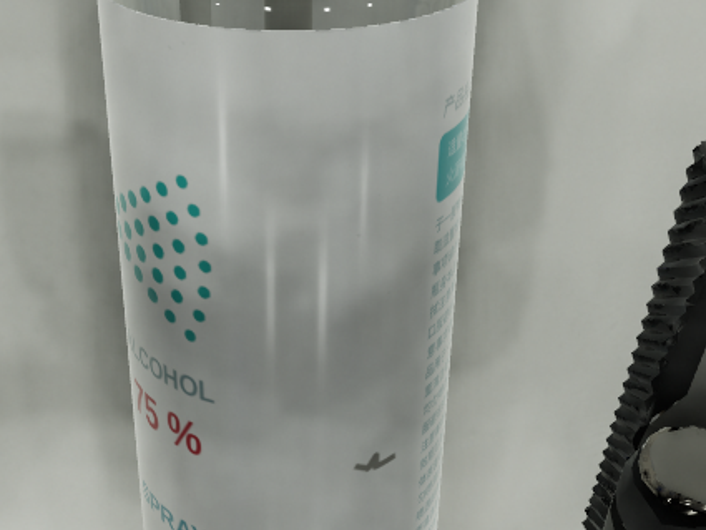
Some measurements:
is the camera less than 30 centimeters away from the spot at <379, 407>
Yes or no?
Yes

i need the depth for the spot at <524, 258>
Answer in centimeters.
16 centimeters or so.

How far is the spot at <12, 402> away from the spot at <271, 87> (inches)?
roughly 3 inches

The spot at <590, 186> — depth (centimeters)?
The depth is 16 centimeters.

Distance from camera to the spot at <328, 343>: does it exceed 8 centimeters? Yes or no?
Yes

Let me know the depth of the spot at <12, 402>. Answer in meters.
0.16 meters from the camera.

